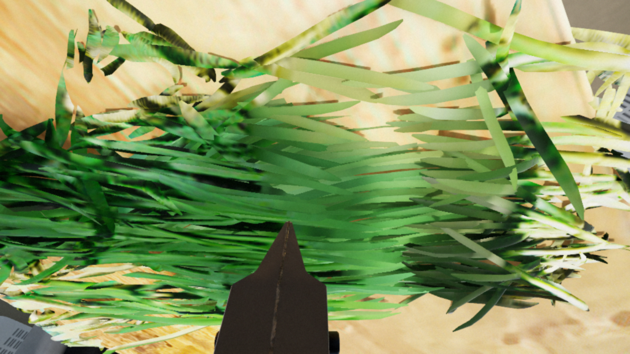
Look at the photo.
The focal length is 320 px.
[INFO] distance camera to the spot at (392, 172) (inches): 7.1
[INFO] the spot at (286, 247) depth (from camera) (inches): 3.8
[INFO] the spot at (247, 241) camera depth (inches): 7.6
[INFO] the spot at (333, 310) range from camera (inches): 9.6
[INFO] est. distance the spot at (286, 247) to the spot at (144, 144) (inches): 4.5
[INFO] closest to lens, the spot at (549, 53) or the spot at (13, 180): spot at (549, 53)
